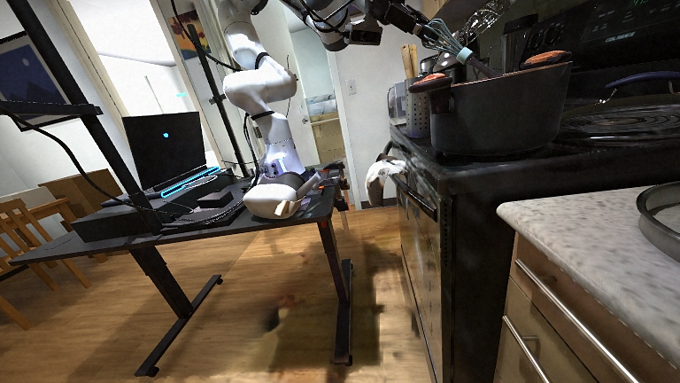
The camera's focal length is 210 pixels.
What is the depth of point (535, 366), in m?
0.304
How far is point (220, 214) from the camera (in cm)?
69.5
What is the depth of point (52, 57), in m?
0.507
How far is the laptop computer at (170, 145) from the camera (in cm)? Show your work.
Real size ≈ 29.6 cm
Opposite edges: (162, 113), (182, 187)
Size in the image = √((182 - 162)² + (187 - 113)²) = 77 px
Depth = focal length · real size / size in the image = 210 · 29.6 / 77 = 80.7 cm
